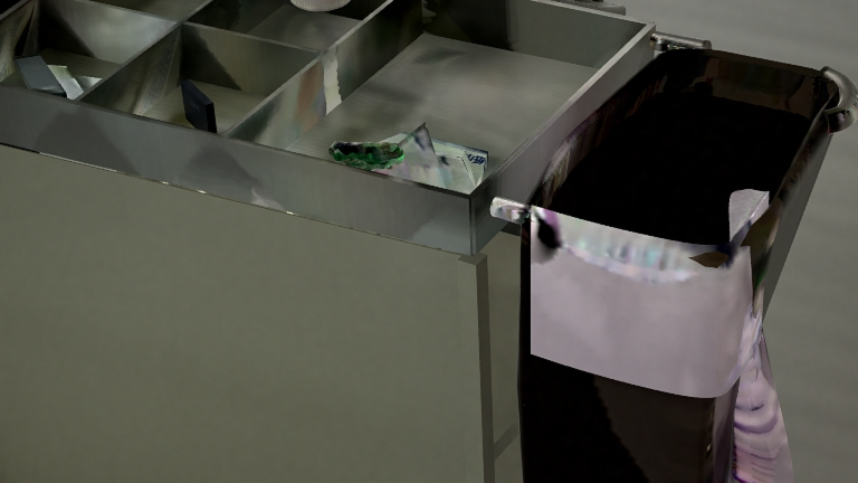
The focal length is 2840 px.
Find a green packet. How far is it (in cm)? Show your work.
Position in the image: (385, 154)
Opposite edges: (332, 155), (404, 155)
Apparent size = 404 - 332 = 72 px
Actual size ≈ 8.2 cm
Depth = focal length * actual size / apparent size = 2840 * 8.2 / 72 = 323.4 cm
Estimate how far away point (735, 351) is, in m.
3.05
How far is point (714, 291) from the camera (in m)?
2.99
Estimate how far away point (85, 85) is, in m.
3.51
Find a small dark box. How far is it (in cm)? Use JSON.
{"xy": [198, 112], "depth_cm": 338.1}
